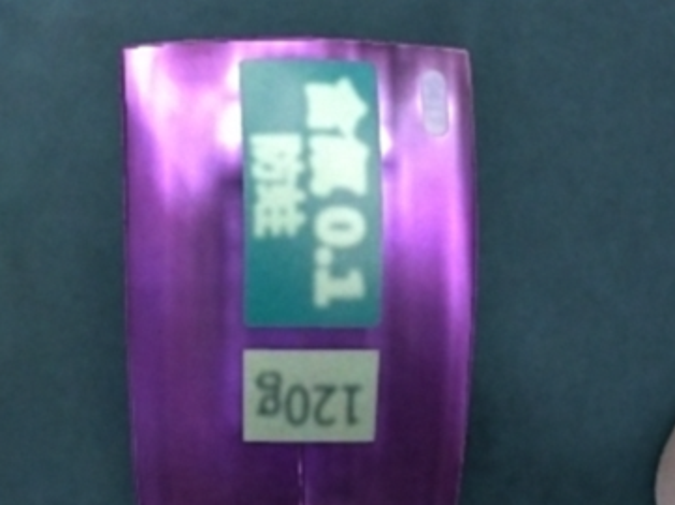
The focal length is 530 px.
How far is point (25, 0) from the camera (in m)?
0.108
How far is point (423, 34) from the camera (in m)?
0.112
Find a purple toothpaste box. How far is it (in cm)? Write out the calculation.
Position in the image: (311, 217)
Edges: (131, 440), (465, 433)
Apparent size = √((465 - 131)² + (440 - 433)²) = 334 px
Physical size ≈ 5.3 cm
Distance from the camera = focal length · physical size / apparent size = 530 · 5.3 / 334 = 8.4 cm
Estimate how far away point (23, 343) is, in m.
0.119
